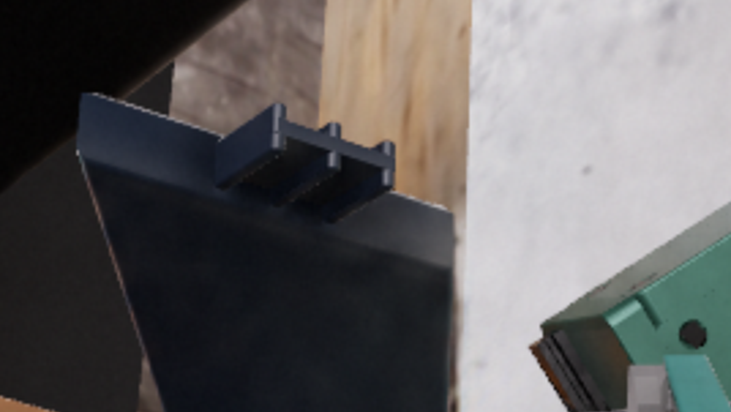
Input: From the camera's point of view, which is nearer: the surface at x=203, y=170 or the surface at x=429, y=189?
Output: the surface at x=203, y=170
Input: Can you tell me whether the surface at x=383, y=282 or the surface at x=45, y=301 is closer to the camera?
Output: the surface at x=383, y=282
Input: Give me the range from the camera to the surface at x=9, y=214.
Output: roughly 111.5 centimeters
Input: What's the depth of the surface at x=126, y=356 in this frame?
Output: roughly 112.7 centimeters
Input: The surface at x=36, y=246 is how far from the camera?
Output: roughly 111.8 centimeters
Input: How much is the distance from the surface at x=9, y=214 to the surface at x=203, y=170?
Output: roughly 95.0 centimeters
